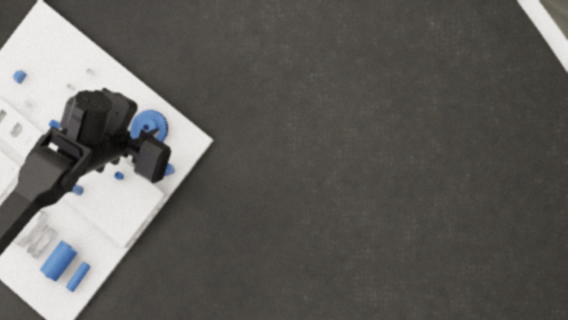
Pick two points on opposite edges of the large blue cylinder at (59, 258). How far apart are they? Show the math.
Actual span ≈ 6.1 cm
Endpoints: (46, 277), (70, 245)
Span in the image = √((70 - 46)² + (277 - 245)²) = 40 px
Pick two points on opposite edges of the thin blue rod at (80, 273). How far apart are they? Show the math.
Actual span ≈ 5.0 cm
Endpoints: (69, 290), (87, 264)
Span in the image = √((87 - 69)² + (290 - 264)²) = 32 px
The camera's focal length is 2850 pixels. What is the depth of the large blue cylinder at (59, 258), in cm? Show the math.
Depth = focal length · actual span / span in the image = 2850 · 6.1 / 40 = 434.6 cm
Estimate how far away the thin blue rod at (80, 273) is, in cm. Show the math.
Depth = focal length · actual span / span in the image = 2850 · 5.0 / 32 = 445.3 cm
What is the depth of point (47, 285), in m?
4.47
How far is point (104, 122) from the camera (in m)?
4.23
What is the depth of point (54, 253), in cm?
444.0
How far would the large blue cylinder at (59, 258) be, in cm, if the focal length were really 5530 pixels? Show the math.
Depth = focal length · actual span / span in the image = 5530 · 6.1 / 40 = 843.3 cm
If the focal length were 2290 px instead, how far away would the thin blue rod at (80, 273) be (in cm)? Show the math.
Depth = focal length · actual span / span in the image = 2290 · 5.0 / 32 = 357.8 cm
